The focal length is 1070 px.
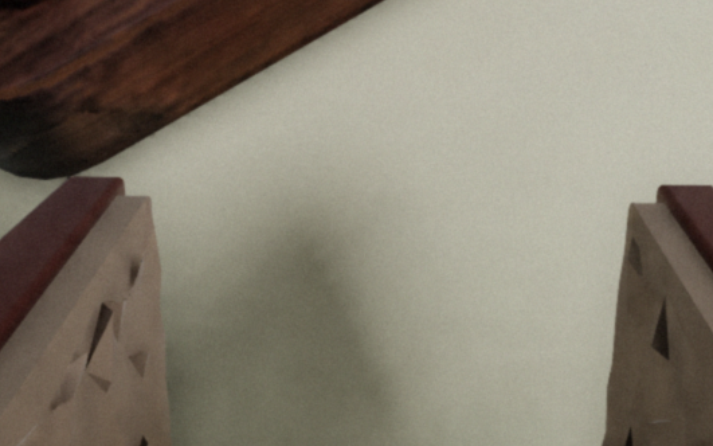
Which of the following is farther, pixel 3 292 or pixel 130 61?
pixel 130 61

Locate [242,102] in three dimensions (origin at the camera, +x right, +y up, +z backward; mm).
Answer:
(-13, 13, -120)

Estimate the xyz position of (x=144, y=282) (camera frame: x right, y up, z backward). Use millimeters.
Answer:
(-13, -4, -65)

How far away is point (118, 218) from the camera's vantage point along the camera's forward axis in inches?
2.50

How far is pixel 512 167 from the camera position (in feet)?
0.381

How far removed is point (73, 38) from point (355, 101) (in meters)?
0.033

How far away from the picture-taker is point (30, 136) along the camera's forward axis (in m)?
0.107

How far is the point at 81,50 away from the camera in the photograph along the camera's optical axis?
0.328 feet

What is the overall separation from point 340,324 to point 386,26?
0.117 ft

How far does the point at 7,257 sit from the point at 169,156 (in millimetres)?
63

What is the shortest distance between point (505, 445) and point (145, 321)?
5.1 cm

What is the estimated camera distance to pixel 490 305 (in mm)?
111

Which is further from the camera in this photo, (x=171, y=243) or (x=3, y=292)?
(x=171, y=243)

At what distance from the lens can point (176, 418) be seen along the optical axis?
10.8 centimetres

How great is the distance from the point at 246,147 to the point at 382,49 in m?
0.019

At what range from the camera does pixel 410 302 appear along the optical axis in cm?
11.1

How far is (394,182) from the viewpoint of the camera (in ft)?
0.381

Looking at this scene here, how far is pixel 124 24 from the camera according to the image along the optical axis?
0.101 metres

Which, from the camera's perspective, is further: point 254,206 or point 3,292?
point 254,206

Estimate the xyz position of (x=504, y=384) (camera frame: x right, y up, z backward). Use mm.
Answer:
(15, -16, -108)
